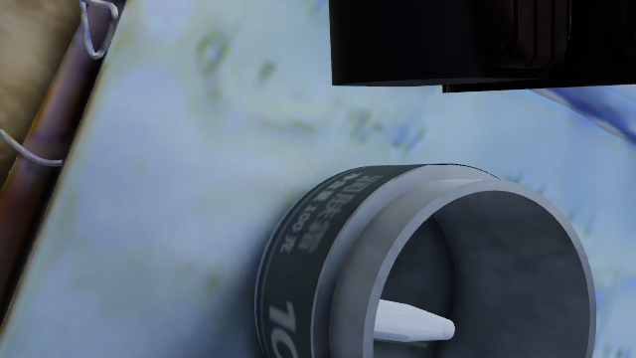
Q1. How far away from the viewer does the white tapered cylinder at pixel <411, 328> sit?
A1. Around 148 millimetres.

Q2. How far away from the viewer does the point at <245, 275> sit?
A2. Around 141 millimetres.

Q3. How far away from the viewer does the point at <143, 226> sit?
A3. Around 128 millimetres.

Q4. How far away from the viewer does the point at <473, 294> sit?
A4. Around 160 millimetres.

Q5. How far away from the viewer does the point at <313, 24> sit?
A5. Around 144 millimetres.

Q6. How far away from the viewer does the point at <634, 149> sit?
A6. Around 199 millimetres.

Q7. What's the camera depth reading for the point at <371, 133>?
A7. Around 155 millimetres.

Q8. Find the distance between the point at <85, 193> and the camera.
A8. Around 121 millimetres.

